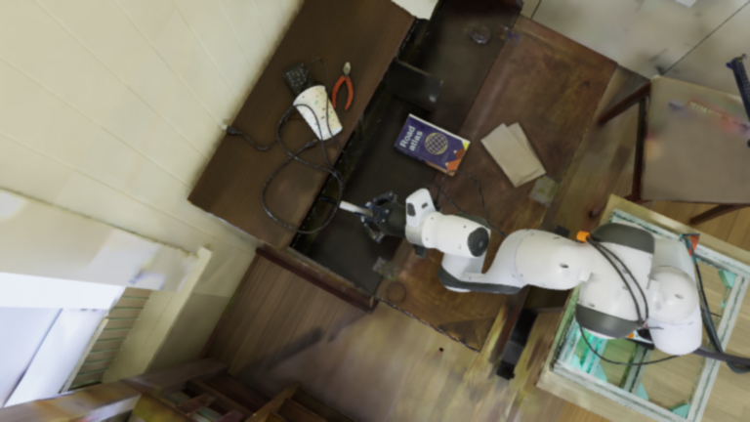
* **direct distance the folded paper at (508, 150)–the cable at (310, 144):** 2.0 ft
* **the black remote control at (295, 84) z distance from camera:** 4.8 ft
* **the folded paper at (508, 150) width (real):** 0.4 ft
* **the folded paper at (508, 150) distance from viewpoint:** 5.7 ft
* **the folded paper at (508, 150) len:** 0.6 ft
